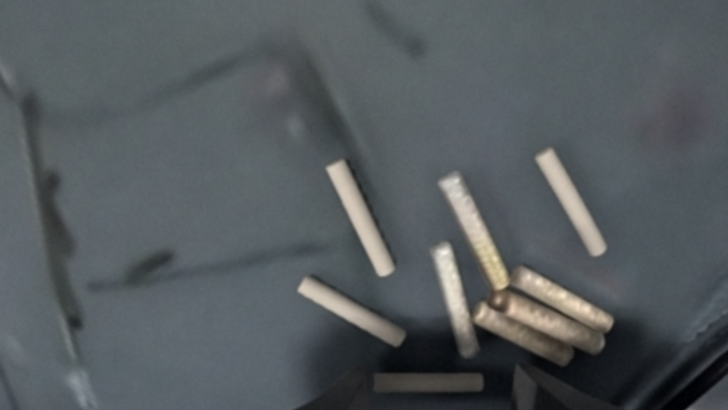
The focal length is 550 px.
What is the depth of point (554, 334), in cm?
12.9
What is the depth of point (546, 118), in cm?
11.3
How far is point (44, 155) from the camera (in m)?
0.115
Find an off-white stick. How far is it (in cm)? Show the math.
Location: (341, 174)
Endpoints: (334, 161), (389, 274)
Span in pixels = sqrt((389 - 334)^2 + (274 - 161)^2) = 126 px
Actual span: about 2.8 cm
Depth = focal length * actual span / span in pixels = 550 * 2.8 / 126 = 12.2 cm
